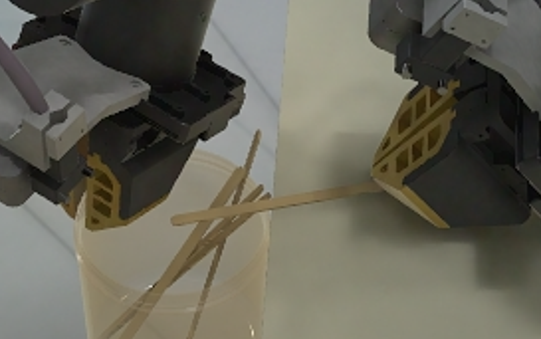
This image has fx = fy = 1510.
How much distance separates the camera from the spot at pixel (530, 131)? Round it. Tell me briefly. 24 inches.
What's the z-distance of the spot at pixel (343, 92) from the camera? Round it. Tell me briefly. About 29 inches.
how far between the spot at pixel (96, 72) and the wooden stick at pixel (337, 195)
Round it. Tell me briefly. Around 5 inches.
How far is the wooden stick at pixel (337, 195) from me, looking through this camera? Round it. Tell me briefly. Estimated at 28 inches.
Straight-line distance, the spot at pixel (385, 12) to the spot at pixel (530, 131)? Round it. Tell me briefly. Best guess: 3 inches.
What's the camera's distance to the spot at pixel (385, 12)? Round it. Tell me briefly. Approximately 24 inches.
